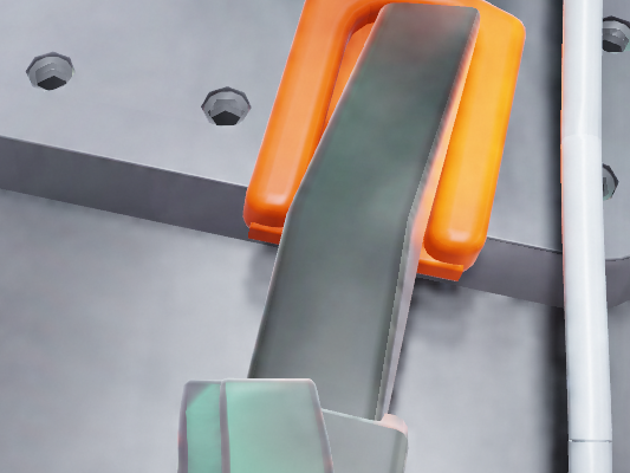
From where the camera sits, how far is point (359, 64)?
16.9cm

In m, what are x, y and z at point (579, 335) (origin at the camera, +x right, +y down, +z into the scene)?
(0.031, 0.012, 0.159)

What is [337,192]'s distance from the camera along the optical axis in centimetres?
14.4

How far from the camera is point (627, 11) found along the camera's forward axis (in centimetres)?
19.6

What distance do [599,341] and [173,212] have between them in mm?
62

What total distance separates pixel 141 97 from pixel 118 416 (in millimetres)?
44

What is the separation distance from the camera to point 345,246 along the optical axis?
13.8 centimetres

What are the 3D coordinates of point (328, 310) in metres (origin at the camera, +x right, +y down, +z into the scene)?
(0.001, 0.007, 0.135)

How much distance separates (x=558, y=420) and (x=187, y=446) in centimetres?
12.3

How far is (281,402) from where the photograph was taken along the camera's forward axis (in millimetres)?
66

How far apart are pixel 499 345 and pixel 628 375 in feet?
0.057

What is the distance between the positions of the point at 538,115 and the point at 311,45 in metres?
0.033

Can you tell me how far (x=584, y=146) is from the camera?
0.545ft

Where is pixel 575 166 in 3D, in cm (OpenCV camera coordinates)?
(3.2, -0.9, 16.6)

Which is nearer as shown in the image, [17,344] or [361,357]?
[361,357]

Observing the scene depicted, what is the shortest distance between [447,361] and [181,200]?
42 millimetres

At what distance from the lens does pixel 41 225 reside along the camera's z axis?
0.189m

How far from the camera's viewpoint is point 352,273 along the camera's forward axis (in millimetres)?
137

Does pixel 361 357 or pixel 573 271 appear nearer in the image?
pixel 361 357

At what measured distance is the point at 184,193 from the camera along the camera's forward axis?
0.183m
